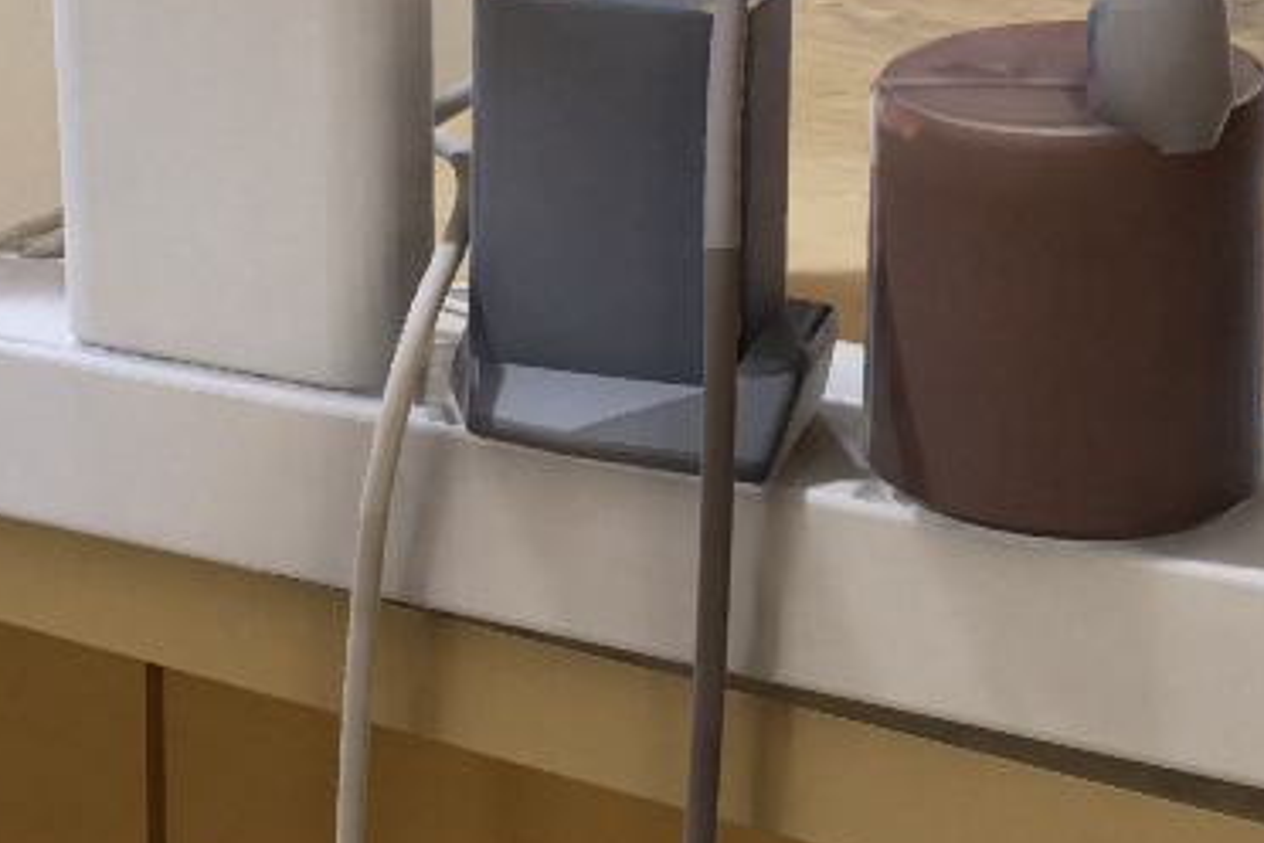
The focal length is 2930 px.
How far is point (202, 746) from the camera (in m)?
0.447
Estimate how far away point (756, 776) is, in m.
0.369
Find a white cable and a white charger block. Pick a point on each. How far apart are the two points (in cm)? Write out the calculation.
White cable: at (457, 236), depth ≈ 37.1 cm
White charger block: at (208, 246), depth ≈ 38.4 cm
Offset in the image plane ≈ 3.3 cm
Depth offset = 38.4 - 37.1 = 1.3 cm
Distance = √(offset in the image plane² + depth offset²) = √(3.3² + 1.3²) = 3.5 cm
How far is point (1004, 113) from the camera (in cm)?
33.4
